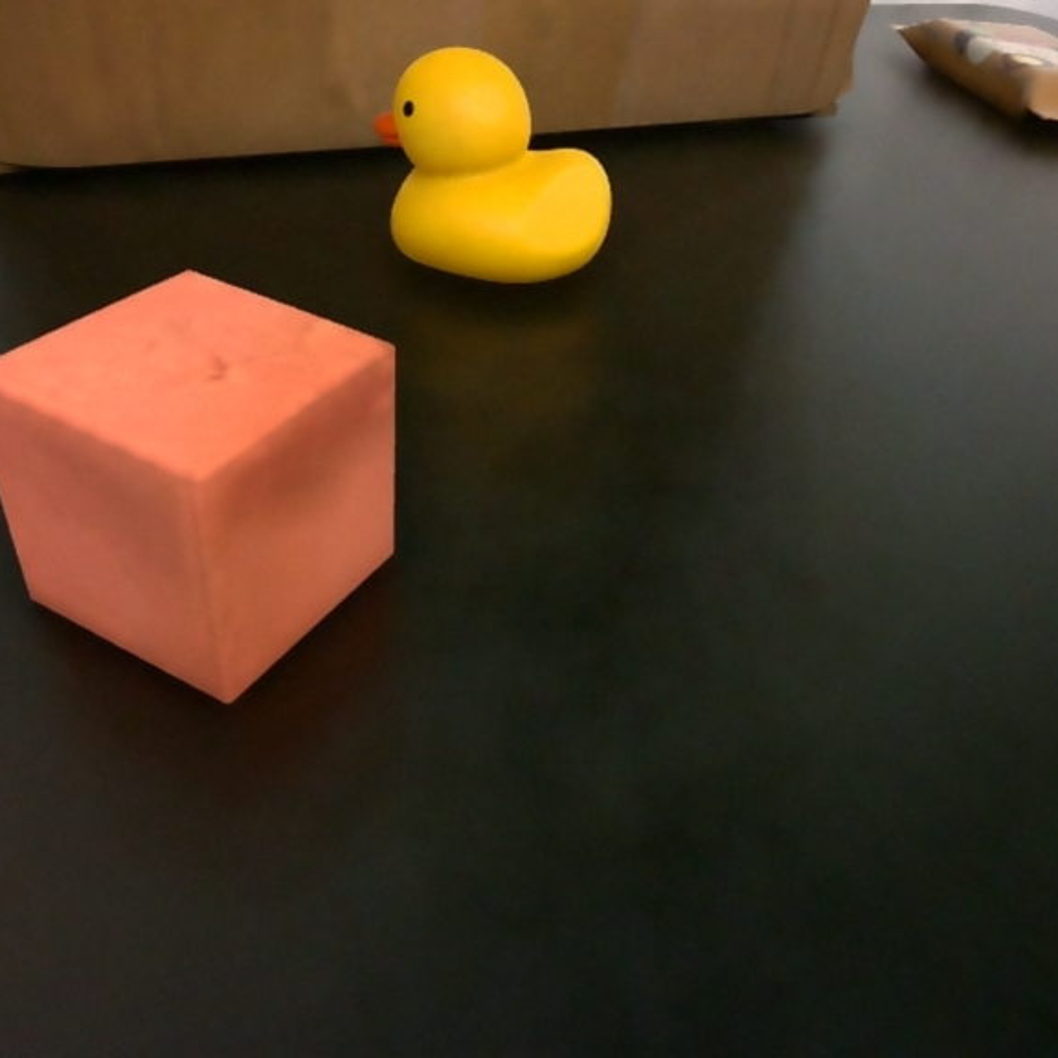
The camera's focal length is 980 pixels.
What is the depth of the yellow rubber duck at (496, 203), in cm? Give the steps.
True size ≈ 5.0 cm
Opposite edges: (395, 97), (565, 275)
Size in the image = sqrt((565 - 395)^2 + (275 - 97)^2) = 246 px
Depth = focal length * true size / size in the image = 980 * 5.0 / 246 = 19.9 cm
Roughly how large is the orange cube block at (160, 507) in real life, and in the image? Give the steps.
True size ≈ 5.1 cm
Opposite edges: (22, 570), (394, 403)
Size in the image = sqrt((394 - 22)^2 + (570 - 403)^2) = 408 px
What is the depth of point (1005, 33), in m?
0.419
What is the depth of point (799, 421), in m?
0.187
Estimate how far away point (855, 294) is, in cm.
23.5
